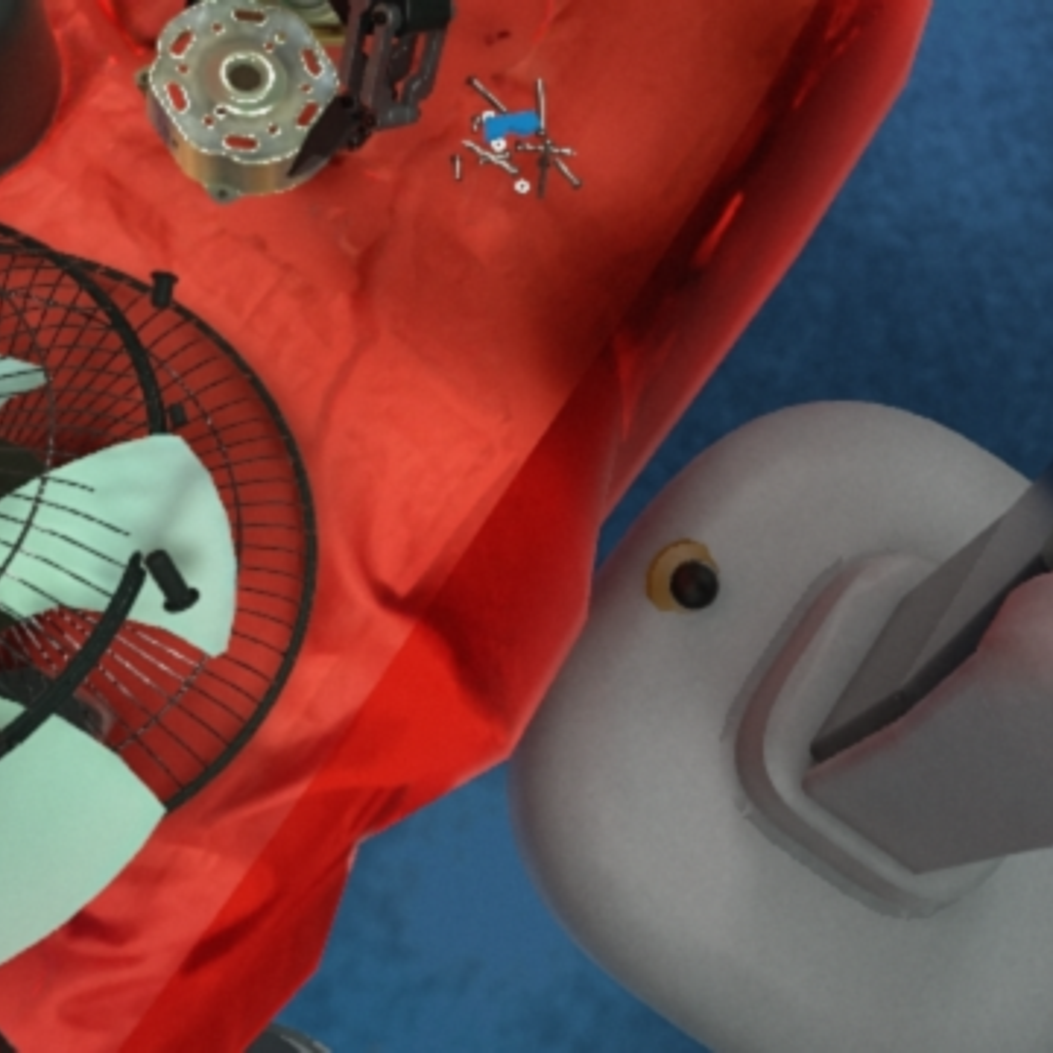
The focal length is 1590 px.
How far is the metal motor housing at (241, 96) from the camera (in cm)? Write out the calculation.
Actual size ≈ 8.0 cm
Opposite edges: (167, 147), (321, 44)
Size in the image = √((321 - 167)² + (147 - 44)²) = 185 px
Distance from the camera = focal length × actual size / size in the image = 1590 × 8.0 / 185 = 68.8 cm
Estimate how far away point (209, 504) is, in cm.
59.9
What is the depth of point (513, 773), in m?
1.33
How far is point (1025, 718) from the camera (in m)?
0.68
